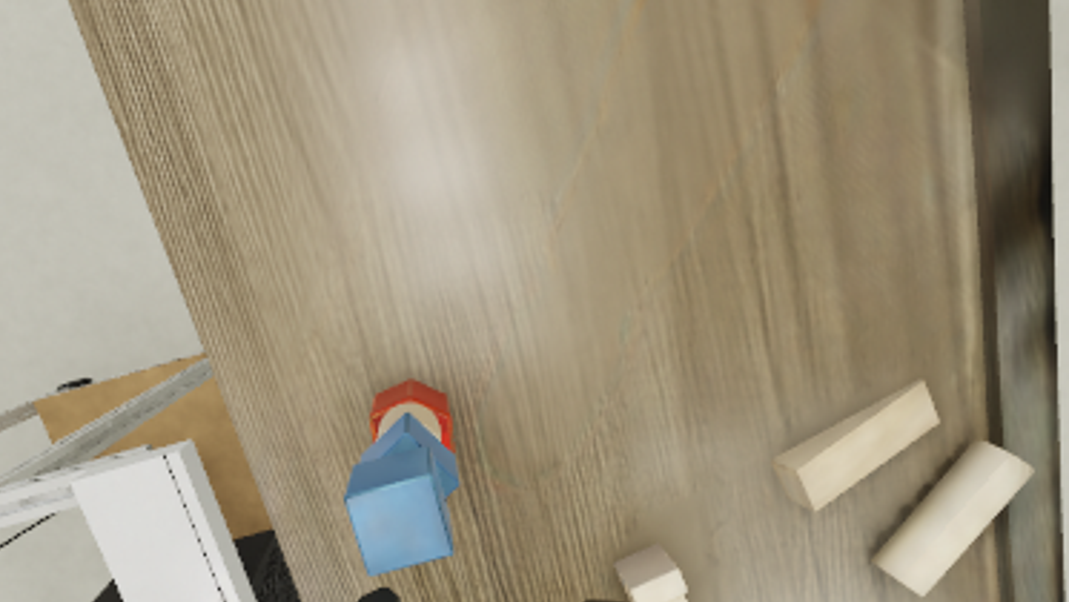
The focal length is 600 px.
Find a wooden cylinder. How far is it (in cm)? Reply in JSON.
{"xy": [918, 563], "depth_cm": 33.5}
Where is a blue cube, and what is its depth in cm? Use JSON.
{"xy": [391, 537], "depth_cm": 19.8}
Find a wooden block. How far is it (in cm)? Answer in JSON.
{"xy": [907, 417], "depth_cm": 33.7}
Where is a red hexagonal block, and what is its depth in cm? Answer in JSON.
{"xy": [416, 397], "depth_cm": 28.6}
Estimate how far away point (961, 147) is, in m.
0.312
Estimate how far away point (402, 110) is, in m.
0.289
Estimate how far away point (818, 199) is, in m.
0.312
